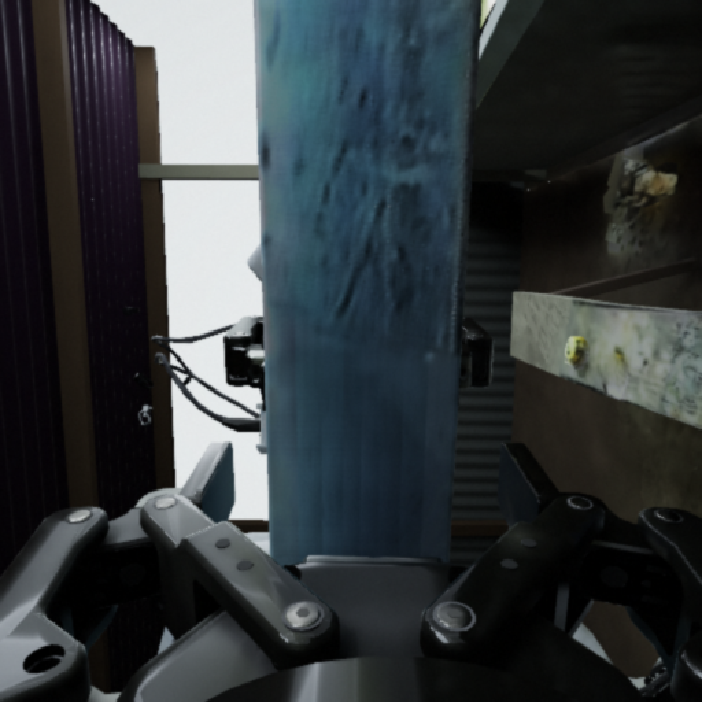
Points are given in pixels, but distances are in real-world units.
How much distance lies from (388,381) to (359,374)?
0.011m

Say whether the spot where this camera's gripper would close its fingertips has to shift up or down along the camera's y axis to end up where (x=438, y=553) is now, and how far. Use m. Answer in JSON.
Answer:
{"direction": "down", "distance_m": 0.048}

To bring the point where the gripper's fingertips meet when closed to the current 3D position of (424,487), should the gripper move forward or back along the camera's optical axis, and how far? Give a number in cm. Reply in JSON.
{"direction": "forward", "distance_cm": 3.0}

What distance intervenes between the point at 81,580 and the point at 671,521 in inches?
5.25

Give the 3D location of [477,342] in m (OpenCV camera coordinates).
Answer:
(0.065, -0.005, 0.288)

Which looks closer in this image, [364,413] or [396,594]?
[396,594]

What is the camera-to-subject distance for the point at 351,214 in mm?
198

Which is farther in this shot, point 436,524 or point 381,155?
point 436,524

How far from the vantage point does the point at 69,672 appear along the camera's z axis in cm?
8.6

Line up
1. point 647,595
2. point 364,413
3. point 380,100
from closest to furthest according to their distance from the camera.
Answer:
point 647,595, point 380,100, point 364,413

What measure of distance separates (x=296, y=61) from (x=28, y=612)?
17.2 cm

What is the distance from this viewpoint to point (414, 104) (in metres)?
0.190

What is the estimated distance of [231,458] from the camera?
176 mm

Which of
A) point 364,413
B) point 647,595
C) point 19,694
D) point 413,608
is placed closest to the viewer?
point 19,694

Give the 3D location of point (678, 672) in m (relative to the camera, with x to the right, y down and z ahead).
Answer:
(0.053, 0.052, 0.090)

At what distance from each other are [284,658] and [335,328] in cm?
13.3

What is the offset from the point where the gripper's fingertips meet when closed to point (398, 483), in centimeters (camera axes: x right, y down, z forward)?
(1.4, 1.7, 3.0)

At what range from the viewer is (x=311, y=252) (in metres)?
0.202

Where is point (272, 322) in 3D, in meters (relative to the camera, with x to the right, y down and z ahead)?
(-0.029, -0.010, 0.208)

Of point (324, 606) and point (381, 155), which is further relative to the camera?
point (381, 155)

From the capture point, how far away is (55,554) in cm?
11.5

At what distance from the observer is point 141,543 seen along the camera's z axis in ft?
0.425

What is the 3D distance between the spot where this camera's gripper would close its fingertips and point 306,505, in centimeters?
4.8

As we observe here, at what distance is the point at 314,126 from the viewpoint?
7.53 inches

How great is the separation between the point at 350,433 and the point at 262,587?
0.396 ft

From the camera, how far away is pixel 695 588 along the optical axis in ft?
0.354

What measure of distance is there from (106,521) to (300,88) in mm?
146
